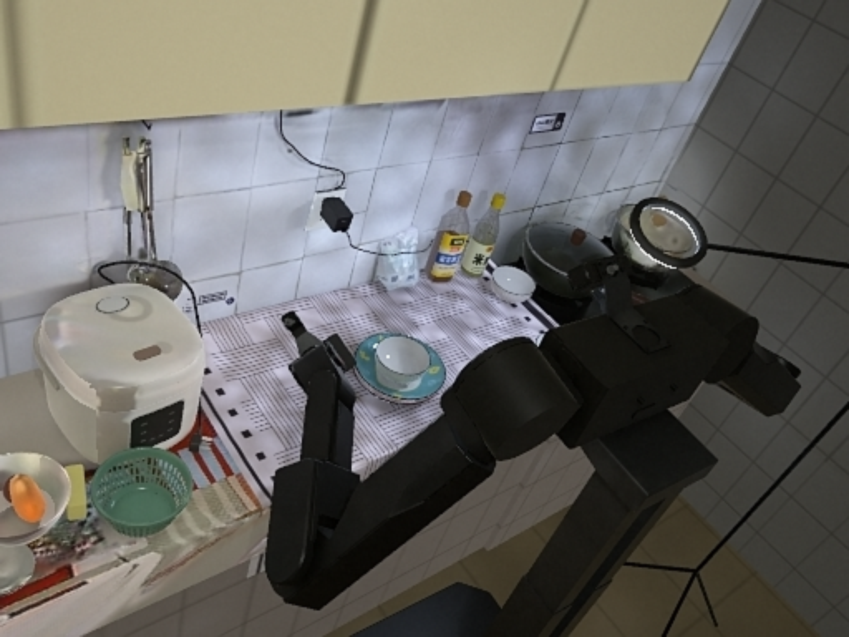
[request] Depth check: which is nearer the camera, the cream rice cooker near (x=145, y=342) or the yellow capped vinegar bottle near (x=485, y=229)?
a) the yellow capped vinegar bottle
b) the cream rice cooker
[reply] b) the cream rice cooker
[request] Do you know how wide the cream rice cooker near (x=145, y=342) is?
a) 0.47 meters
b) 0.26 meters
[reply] b) 0.26 meters
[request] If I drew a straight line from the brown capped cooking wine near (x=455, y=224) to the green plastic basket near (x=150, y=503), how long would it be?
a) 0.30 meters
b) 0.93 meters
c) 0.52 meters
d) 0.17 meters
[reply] b) 0.93 meters
